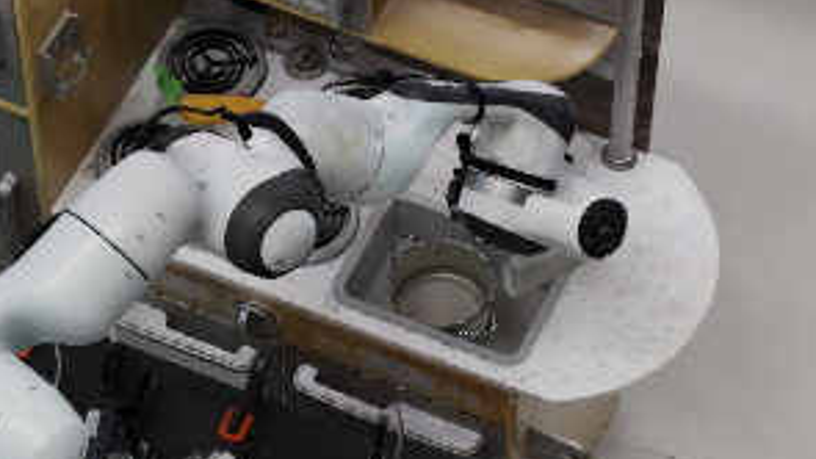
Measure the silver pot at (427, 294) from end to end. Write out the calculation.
Real size ≈ 13.2 cm
Opposite edges: (387, 278), (494, 295)
Apparent size = √((494 − 387)² + (295 − 278)²) = 108 px
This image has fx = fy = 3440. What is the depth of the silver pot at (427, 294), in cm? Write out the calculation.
Distance from the camera = focal length × real size / apparent size = 3440 × 13.2 / 108 = 420.4 cm
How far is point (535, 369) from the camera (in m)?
4.036
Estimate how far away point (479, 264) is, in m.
4.139
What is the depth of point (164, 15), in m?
4.264
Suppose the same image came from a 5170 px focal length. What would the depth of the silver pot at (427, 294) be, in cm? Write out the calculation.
Distance from the camera = focal length × real size / apparent size = 5170 × 13.2 / 108 = 631.9 cm
